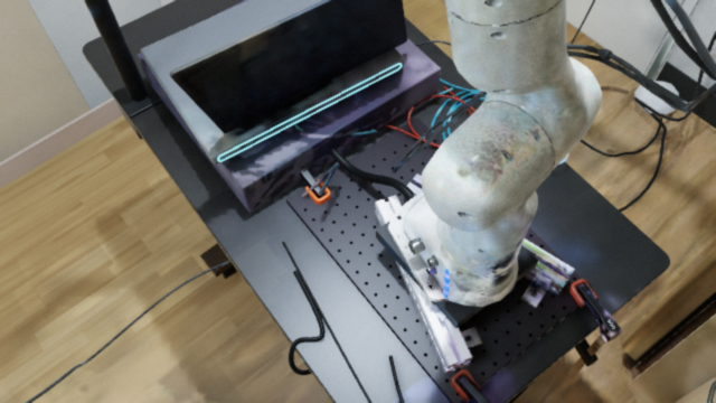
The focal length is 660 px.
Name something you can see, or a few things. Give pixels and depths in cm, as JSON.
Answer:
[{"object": "grey box", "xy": [228, 93], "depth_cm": 102.7}]

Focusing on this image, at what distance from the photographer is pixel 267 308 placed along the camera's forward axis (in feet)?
3.564

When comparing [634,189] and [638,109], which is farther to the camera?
[638,109]

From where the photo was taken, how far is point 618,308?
1078mm

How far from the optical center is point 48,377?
1.852m

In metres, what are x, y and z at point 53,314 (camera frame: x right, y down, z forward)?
(-0.900, 0.332, 1.949)

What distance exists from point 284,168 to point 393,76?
10.81 inches

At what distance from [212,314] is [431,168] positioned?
4.556 ft

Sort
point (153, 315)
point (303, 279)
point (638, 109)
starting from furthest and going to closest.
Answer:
point (638, 109)
point (153, 315)
point (303, 279)

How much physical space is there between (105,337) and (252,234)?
987 mm

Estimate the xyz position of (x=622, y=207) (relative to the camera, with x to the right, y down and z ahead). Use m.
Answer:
(0.839, 0.020, 2.091)

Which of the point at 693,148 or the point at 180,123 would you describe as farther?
the point at 693,148

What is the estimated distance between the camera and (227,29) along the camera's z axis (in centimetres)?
125.9

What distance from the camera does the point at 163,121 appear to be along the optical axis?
4.229ft

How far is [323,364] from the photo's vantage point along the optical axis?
3.401 feet

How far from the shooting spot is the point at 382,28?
113.5 centimetres

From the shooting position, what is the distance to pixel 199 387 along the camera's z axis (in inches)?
72.10

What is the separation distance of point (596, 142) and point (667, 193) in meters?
0.276
